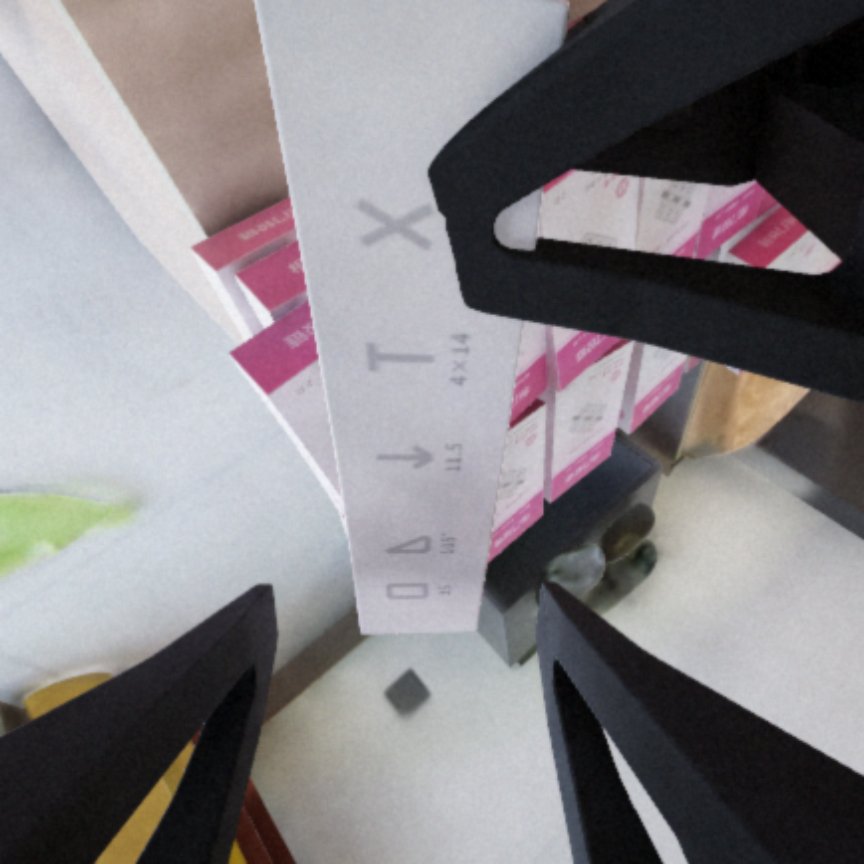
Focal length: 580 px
If I wanted my jaws lined up with point x=632, y=217, how far would I slide sideways?
=> Right 10.7 centimeters
To aim straight at point x=632, y=217, how far up or down in the gripper frame should the gripper travel?
=> Up 6.0 centimeters
how far till the fingertips are even with point x=721, y=162
=> 4.5 centimeters
Please report the left/right offset of point x=273, y=261 from the gripper.
=> Left 5.3 centimeters
